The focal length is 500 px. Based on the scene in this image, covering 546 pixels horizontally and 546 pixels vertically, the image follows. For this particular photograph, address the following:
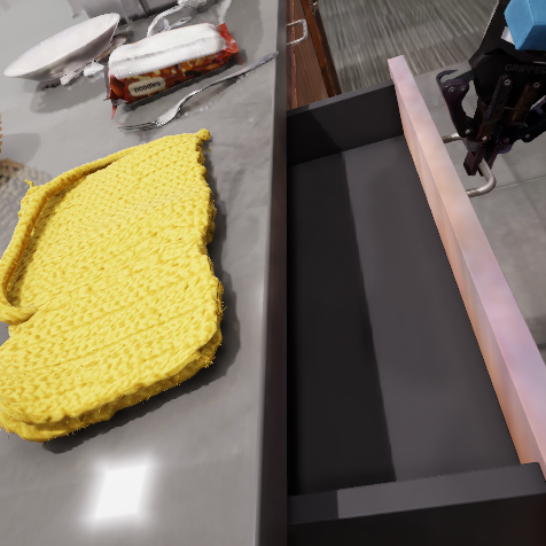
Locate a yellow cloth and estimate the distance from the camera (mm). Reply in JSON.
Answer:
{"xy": [85, 313], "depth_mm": 326}

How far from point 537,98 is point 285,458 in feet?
1.22

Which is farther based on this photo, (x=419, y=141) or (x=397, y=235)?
(x=397, y=235)

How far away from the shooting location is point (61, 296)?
347 mm

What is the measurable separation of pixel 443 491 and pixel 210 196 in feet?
0.80

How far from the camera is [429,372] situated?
37.7 centimetres

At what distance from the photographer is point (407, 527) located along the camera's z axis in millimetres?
271

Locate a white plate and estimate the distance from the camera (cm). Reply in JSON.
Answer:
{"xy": [62, 45], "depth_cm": 89.9}

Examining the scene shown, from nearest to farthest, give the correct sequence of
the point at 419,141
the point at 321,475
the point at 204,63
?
1. the point at 321,475
2. the point at 419,141
3. the point at 204,63

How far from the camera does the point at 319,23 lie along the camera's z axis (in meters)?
1.98

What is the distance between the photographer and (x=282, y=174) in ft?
1.44

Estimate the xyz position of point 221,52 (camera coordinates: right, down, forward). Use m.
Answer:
(-0.061, -0.263, 0.578)

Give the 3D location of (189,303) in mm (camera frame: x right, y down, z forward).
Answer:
(-49, 18, 297)

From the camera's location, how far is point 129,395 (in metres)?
0.27

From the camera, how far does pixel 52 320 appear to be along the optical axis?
0.33 meters

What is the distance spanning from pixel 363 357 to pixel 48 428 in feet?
0.77

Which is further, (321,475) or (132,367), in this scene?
(321,475)

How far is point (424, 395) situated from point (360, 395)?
4.8 cm

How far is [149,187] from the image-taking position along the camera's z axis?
412mm
